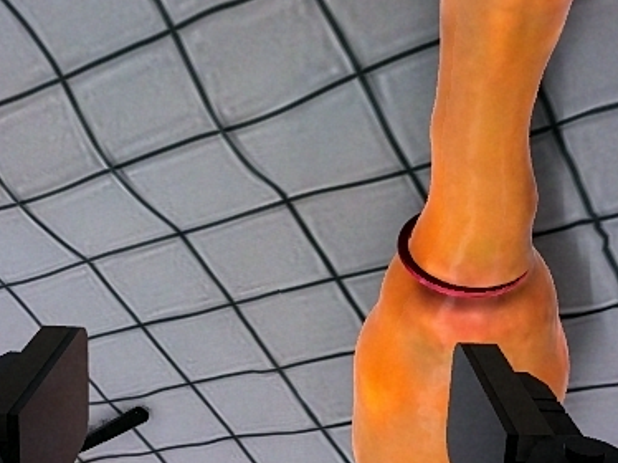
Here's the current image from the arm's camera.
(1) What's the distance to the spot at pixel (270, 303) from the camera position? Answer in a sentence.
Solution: The distance from the camera to the spot at pixel (270, 303) is 33.4cm.
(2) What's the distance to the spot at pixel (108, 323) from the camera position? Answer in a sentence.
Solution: The distance from the camera to the spot at pixel (108, 323) is 36.5cm.
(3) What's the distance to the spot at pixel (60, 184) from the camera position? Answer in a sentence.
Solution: The distance from the camera to the spot at pixel (60, 184) is 30.8cm.
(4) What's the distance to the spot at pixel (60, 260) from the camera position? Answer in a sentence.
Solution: The distance from the camera to the spot at pixel (60, 260) is 34.4cm.
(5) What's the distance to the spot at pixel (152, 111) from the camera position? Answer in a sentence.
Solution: The distance from the camera to the spot at pixel (152, 111) is 28.0cm.
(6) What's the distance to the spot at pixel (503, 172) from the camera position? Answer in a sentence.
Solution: The distance from the camera to the spot at pixel (503, 172) is 23.0cm.
